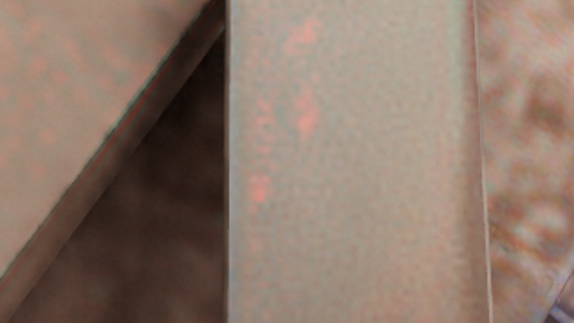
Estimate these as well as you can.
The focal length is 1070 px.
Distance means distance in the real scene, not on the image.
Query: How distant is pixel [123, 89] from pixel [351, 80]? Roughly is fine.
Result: Somewhere around 3 centimetres.
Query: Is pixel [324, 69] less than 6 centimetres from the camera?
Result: nope
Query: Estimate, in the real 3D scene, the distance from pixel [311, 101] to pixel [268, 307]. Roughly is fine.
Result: They're about 2 centimetres apart.
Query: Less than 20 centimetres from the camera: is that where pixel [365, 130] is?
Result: yep
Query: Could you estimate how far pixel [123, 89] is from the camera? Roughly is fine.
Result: Around 13 centimetres.
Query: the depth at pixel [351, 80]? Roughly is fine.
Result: I'd say 12 centimetres.
